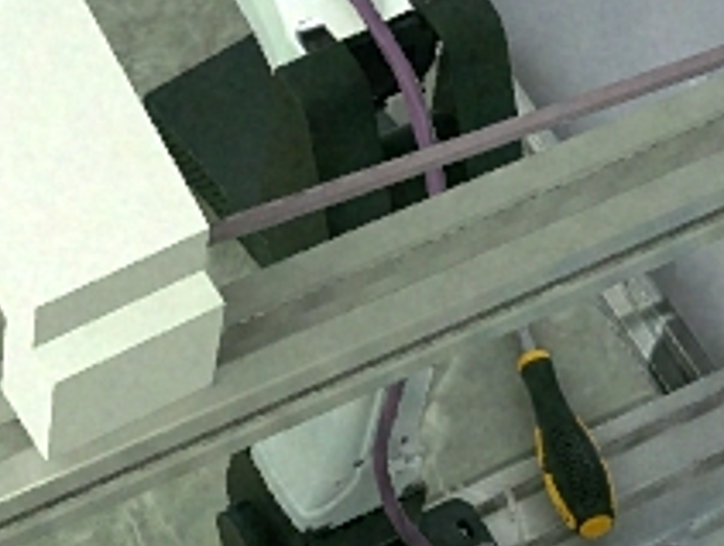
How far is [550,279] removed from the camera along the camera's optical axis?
0.99 m

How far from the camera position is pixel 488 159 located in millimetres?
1593

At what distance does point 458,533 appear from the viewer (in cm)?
196.7

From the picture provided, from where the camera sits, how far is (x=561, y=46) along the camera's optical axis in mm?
2141

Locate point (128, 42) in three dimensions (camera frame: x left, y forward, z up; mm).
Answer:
(122, 2118, 121)

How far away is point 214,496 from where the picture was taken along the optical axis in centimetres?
198.9

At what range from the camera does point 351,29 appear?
1.56 metres

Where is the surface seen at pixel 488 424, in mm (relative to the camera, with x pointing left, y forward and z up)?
(-63, 2026, -76)

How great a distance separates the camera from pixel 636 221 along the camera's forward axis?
996 mm

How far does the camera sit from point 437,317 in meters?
0.98

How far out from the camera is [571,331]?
6.754 feet

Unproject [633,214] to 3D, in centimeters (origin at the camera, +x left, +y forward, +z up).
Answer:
(-6.7, 99.7, 1.4)
